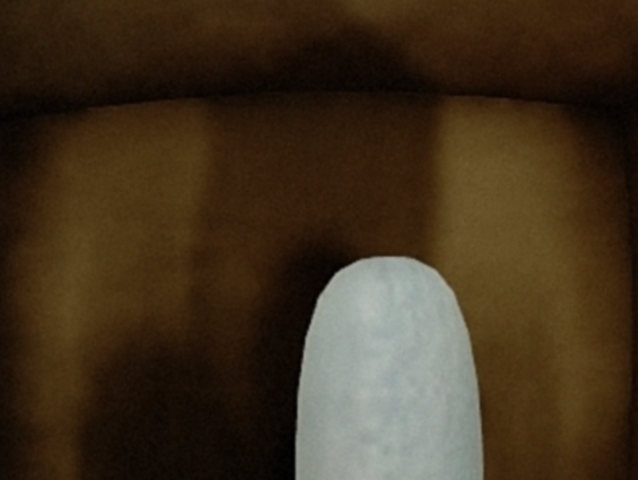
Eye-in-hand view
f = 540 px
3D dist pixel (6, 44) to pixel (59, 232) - 8cm
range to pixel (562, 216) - 18cm
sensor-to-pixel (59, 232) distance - 19cm
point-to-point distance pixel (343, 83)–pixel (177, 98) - 6cm
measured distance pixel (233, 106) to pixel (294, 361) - 9cm
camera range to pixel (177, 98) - 20cm
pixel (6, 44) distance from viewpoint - 15cm
